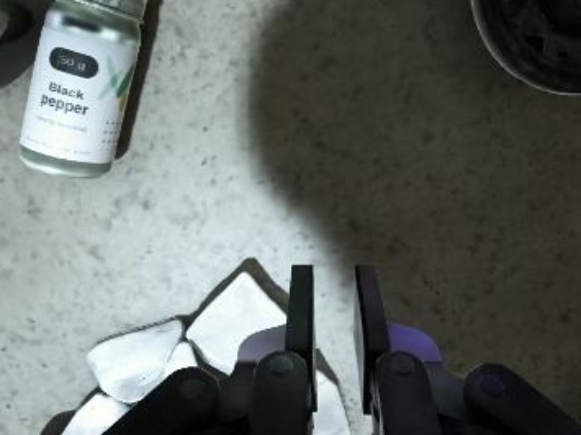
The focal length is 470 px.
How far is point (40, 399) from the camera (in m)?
0.295
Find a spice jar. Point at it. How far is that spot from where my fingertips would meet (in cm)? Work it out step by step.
Where the fingertips would meet: pixel (335, 290), depth ≈ 15.1 cm
Spice jar: pixel (89, 51), depth ≈ 22.3 cm
Ahead = object depth − fingertip depth = 22.3 − 15.1 = 7.2 cm
Right of the fingertips ≈ -11.6 cm
Down from the fingertips ≈ -9.2 cm
Total distance = √(ahead² + right² + down²) = √(7.2² + (-11.6)² + (-9.2)²) = 16.5 cm
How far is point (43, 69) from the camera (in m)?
0.225
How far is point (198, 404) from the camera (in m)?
0.096
